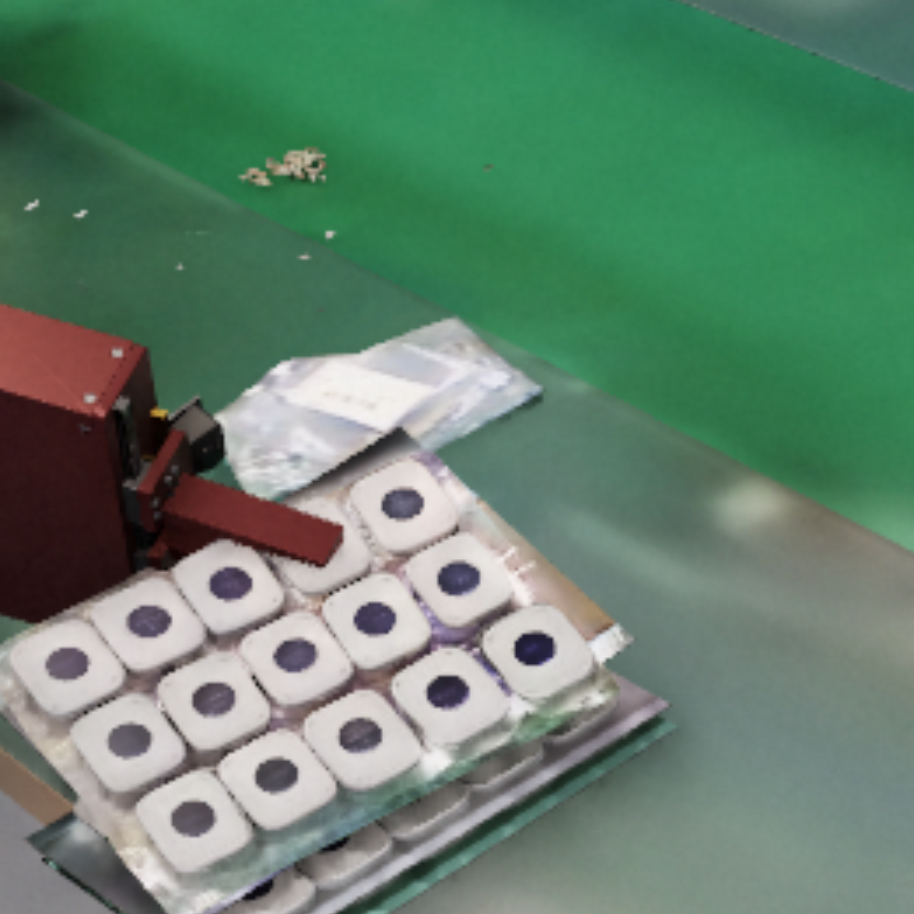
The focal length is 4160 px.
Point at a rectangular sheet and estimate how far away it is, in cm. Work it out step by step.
Pixel: (337, 730)
Opposite edges: (80, 795), (533, 546)
Apparent span = √((533 - 80)² + (795 - 546)²) = 517 px
True span ≈ 22.3 cm
Distance from the camera = focal length · true span / apparent span = 4160 · 22.3 / 517 = 179.4 cm
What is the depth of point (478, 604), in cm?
174.8
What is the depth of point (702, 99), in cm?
226.6
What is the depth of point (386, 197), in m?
2.252
